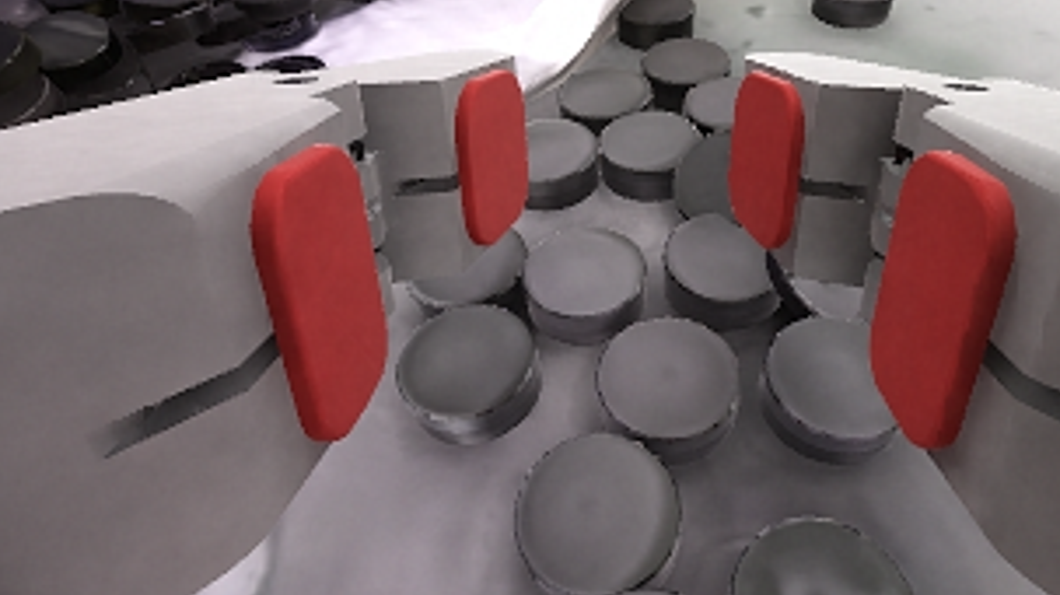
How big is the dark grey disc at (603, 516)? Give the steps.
Physical span ≈ 3.5 cm
Edges: (518, 548), (678, 489)
Apparent span = sqrt((678 - 518)^2 + (548 - 489)^2) = 171 px
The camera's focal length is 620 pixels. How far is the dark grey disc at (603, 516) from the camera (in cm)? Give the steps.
Depth = focal length * physical span / apparent span = 620 * 3.5 / 171 = 12.7 cm
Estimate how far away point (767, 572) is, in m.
0.120
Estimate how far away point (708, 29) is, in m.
0.282
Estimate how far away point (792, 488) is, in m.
0.143
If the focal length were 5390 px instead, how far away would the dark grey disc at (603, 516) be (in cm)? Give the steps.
Depth = focal length * physical span / apparent span = 5390 * 3.5 / 171 = 110.3 cm
